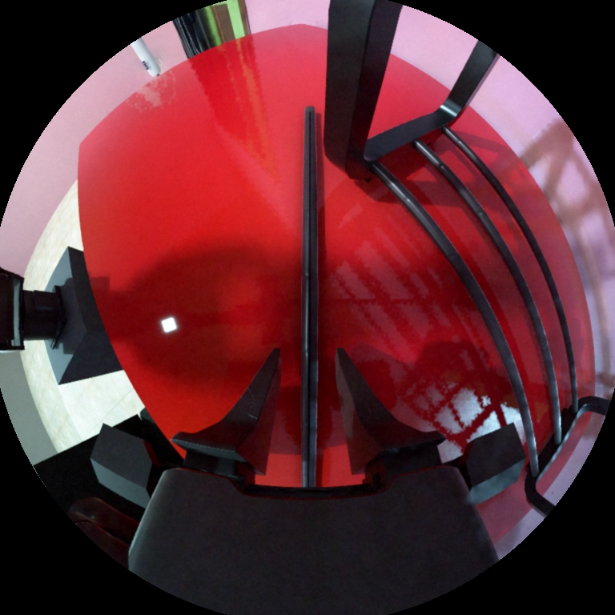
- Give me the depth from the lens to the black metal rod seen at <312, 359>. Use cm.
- 13.9 centimetres
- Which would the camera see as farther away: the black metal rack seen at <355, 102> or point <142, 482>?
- the black metal rack seen at <355, 102>
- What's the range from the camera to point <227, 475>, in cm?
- 6.5 centimetres
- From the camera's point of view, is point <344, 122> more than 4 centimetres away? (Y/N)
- Y
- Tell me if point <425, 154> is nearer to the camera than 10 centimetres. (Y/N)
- N
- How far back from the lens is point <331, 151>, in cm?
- 10.8 centimetres
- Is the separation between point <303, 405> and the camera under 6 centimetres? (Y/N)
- N
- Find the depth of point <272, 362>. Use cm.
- 11.5 centimetres
